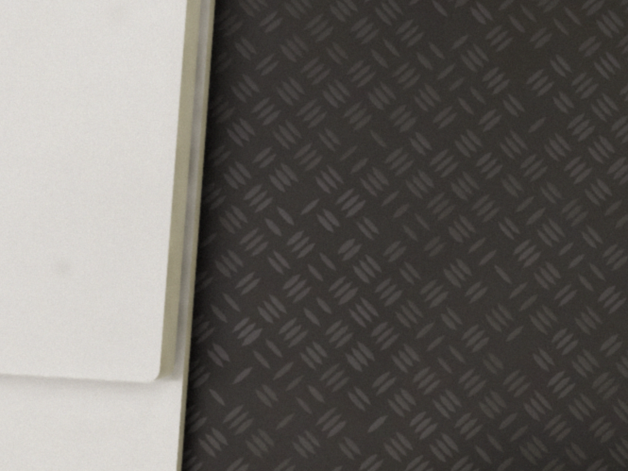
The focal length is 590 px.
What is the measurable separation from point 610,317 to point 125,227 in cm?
12.7

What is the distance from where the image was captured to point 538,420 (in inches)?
5.93

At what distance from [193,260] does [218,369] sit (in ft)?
0.097

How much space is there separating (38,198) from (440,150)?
3.98 inches

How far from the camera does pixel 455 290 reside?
0.156 meters

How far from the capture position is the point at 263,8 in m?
0.169

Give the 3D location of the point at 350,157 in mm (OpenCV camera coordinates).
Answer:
(10, -20, 162)

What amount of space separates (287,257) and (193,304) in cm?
2.8

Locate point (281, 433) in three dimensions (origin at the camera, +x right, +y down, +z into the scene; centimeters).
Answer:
(-0.8, 5.3, 15.0)

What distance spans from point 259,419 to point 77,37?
10.2 centimetres

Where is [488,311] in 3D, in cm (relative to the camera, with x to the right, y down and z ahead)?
(4.7, 2.1, 15.5)

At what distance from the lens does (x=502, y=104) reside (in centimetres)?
16.5

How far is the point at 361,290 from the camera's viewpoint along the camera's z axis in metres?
0.157

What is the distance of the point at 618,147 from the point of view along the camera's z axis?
0.163 meters

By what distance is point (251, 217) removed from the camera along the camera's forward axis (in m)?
0.160

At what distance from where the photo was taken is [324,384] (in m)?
0.152

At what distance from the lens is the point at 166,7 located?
0.482 feet

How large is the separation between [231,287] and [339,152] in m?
0.046
